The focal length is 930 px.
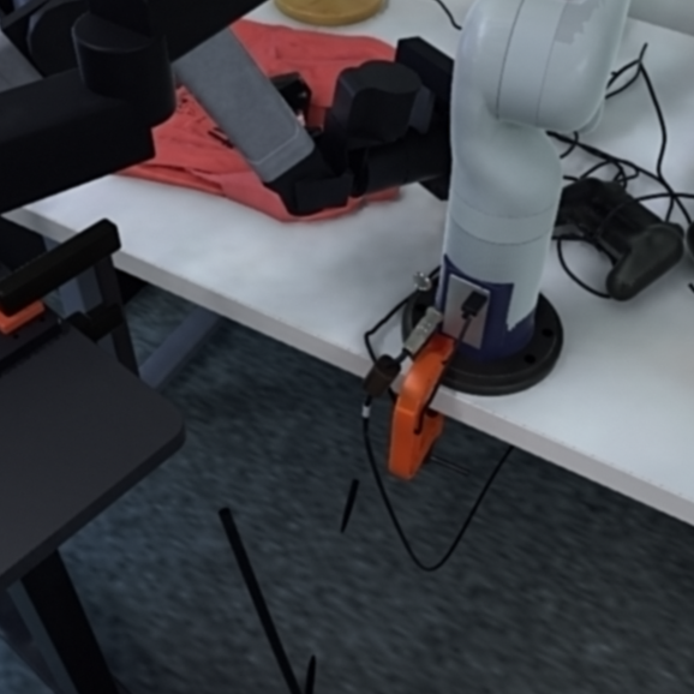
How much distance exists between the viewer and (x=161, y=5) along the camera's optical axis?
0.22 m

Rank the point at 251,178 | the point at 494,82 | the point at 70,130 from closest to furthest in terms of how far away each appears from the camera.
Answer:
the point at 70,130
the point at 494,82
the point at 251,178

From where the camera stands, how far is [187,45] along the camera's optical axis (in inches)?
9.06

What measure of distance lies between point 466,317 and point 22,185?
593mm

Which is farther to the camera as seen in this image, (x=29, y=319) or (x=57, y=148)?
(x=29, y=319)

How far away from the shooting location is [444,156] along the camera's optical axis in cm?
89.4

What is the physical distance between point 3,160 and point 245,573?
881 millimetres

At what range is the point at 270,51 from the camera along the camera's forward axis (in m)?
1.21

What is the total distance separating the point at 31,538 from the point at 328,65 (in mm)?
744

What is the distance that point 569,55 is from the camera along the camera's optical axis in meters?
0.63

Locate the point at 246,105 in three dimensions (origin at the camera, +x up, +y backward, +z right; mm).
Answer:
(194, -748, -80)

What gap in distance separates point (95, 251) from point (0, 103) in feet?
1.93

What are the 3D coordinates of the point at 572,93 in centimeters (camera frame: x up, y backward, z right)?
(17.7, -63.9, 15.7)

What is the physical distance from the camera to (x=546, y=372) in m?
0.87

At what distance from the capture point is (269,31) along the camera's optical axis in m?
1.26

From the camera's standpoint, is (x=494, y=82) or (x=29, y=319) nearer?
(x=494, y=82)

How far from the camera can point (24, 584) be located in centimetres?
105.3
